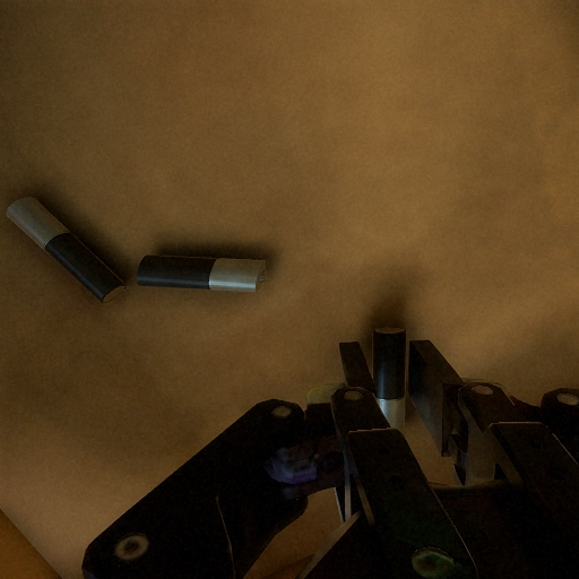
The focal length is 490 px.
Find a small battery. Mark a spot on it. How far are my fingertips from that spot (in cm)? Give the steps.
Where the fingertips would meet: at (384, 369), depth: about 17.0 cm
Small battery: at (170, 275), depth: about 16.4 cm
Forward = object depth - fingertip depth = 16.4 - 17.0 = -0.6 cm
Right of the fingertips: about -7.3 cm
Down from the fingertips: about -3.2 cm
Distance = sqrt(forward^2 + right^2 + down^2) = sqrt((-0.6)^2 + (-7.3)^2 + (-3.2)^2) = 8.0 cm
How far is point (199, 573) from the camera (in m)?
0.073
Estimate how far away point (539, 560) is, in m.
0.076
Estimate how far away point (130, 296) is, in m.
0.177
